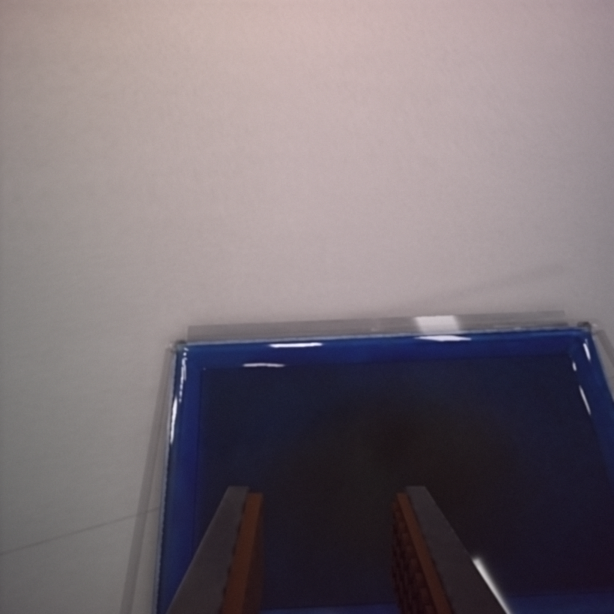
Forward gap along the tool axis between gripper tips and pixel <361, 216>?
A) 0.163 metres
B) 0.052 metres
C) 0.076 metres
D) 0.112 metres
D) 0.112 metres

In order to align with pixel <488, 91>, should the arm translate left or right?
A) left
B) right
B) right

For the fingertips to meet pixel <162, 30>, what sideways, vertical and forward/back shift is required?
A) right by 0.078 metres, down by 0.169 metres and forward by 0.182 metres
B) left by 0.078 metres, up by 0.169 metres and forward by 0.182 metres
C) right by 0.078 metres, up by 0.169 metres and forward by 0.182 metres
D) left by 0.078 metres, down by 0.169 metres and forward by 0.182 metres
B) left by 0.078 metres, up by 0.169 metres and forward by 0.182 metres

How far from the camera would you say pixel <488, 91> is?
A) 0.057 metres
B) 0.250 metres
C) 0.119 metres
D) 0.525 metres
B) 0.250 metres

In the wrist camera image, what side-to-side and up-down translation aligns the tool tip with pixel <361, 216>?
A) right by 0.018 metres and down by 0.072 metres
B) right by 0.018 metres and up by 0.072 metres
B) right by 0.018 metres and up by 0.072 metres

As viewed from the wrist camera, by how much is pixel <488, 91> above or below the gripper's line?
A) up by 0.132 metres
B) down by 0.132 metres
A) up by 0.132 metres

